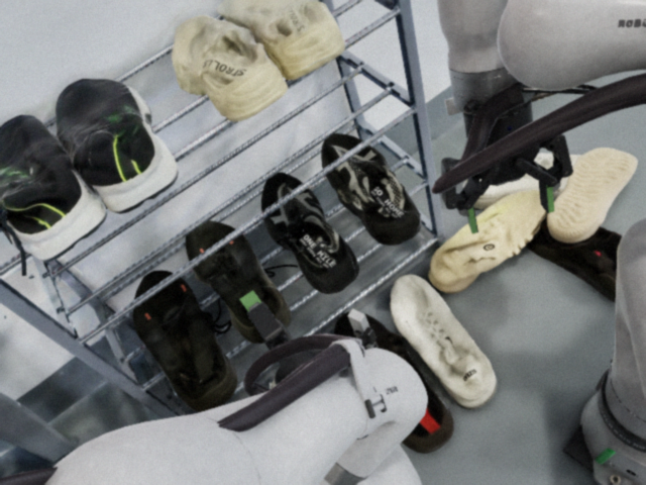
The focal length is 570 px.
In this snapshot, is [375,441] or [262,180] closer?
[375,441]

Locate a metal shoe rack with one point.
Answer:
(42,320)

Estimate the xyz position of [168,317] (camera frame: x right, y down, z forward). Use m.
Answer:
(-0.244, 0.119, 0.898)

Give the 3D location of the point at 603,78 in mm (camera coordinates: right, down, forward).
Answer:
(608, -356, 1236)

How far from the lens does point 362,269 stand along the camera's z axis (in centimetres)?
111.3

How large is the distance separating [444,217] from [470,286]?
6.55 inches

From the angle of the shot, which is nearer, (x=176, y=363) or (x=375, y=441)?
(x=375, y=441)

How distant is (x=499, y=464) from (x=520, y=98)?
1.816ft

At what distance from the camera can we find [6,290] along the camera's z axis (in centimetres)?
61.8

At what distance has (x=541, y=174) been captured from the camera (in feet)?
2.22

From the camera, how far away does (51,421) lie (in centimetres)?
109.8

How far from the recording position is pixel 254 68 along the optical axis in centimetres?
60.7

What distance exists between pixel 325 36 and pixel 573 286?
2.083 feet

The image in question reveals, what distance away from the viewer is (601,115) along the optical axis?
46.3cm

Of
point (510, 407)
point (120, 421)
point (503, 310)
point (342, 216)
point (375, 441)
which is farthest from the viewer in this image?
point (342, 216)

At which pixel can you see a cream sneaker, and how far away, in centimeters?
[496, 222], 104.5 centimeters

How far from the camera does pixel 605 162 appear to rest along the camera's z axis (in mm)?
1051

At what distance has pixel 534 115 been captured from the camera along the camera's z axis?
48.26 inches

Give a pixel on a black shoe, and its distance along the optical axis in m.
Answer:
(185, 347), 0.825 m

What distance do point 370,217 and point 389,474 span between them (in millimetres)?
387
